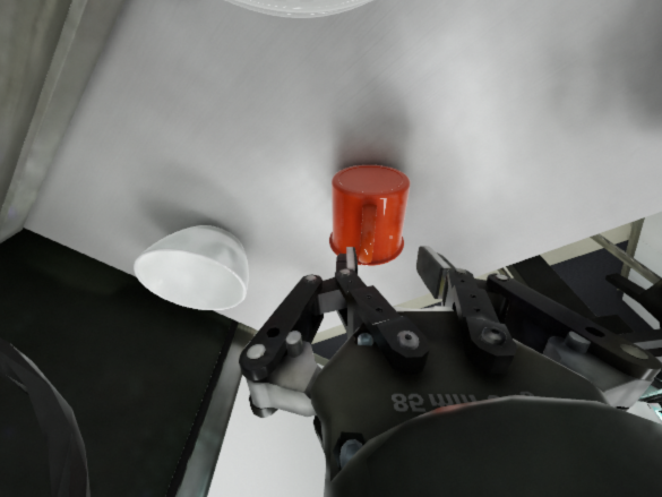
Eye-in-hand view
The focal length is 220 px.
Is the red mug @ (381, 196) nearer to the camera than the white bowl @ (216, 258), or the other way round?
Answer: The red mug
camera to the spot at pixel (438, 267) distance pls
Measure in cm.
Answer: 12.7 centimetres
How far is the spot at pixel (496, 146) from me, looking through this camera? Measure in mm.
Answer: 228 millimetres
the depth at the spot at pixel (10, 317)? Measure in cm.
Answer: 33.7 centimetres
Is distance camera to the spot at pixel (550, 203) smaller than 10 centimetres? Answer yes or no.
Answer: No
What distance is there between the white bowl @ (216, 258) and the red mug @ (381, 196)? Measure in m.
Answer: 0.200 metres
